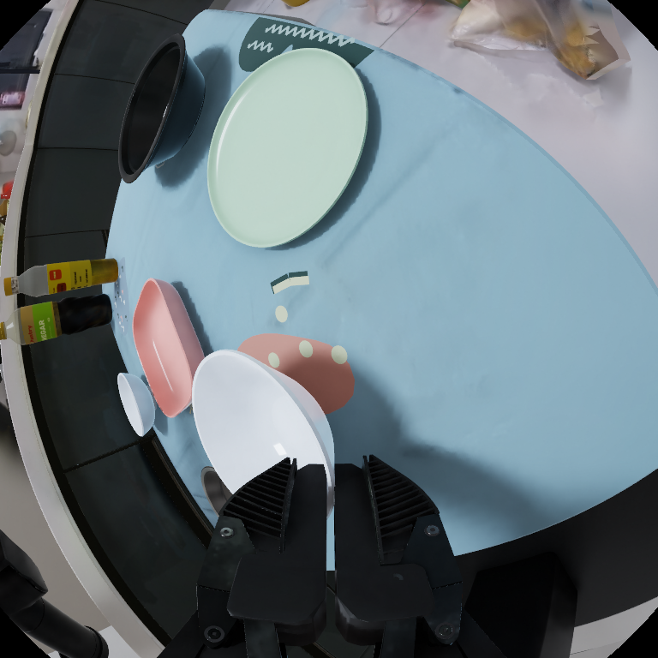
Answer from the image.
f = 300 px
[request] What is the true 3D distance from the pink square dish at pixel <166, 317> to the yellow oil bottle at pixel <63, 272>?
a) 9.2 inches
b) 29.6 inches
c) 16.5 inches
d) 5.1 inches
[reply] a) 9.2 inches
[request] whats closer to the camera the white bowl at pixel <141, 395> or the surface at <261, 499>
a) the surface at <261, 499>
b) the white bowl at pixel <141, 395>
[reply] a) the surface at <261, 499>
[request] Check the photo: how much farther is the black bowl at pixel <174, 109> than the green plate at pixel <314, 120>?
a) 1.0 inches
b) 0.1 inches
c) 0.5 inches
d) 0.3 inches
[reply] a) 1.0 inches
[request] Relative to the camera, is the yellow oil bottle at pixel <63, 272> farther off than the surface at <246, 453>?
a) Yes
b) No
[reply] a) Yes
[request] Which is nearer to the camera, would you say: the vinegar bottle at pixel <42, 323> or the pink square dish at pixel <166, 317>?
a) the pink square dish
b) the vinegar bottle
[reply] a) the pink square dish
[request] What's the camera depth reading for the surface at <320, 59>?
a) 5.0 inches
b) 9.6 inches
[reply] a) 5.0 inches
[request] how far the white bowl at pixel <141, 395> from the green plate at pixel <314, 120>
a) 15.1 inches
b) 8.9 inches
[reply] a) 15.1 inches
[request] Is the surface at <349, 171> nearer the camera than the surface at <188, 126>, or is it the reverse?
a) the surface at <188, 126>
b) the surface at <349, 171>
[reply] b) the surface at <349, 171>
